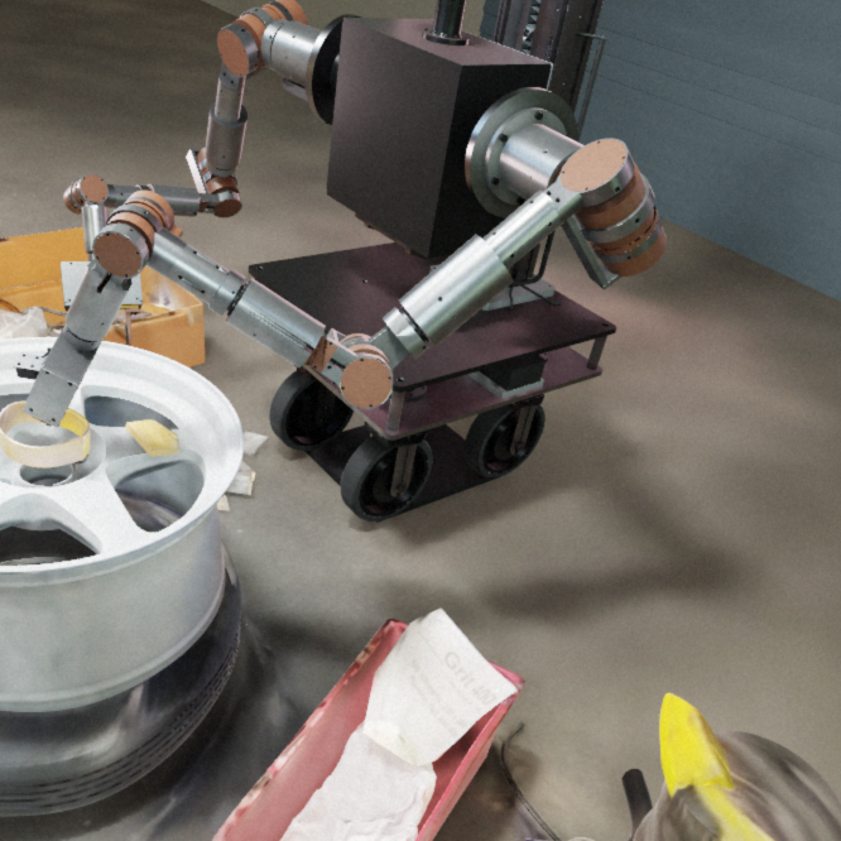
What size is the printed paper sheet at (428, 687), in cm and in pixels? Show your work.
Physical size ~ 19.0 cm
Edges: (373, 740), (474, 646)
Size in the image = sqrt((474 - 373)**2 + (740 - 646)**2) = 138 px
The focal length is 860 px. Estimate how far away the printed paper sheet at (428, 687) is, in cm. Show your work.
Depth = focal length * physical size / size in the image = 860 * 19.0 / 138 = 118.4 cm
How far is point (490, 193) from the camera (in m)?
1.215
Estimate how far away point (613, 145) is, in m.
1.008
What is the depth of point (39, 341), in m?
1.242
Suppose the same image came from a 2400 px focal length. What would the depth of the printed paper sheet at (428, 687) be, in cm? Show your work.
Depth = focal length * physical size / size in the image = 2400 * 19.0 / 138 = 330.4 cm
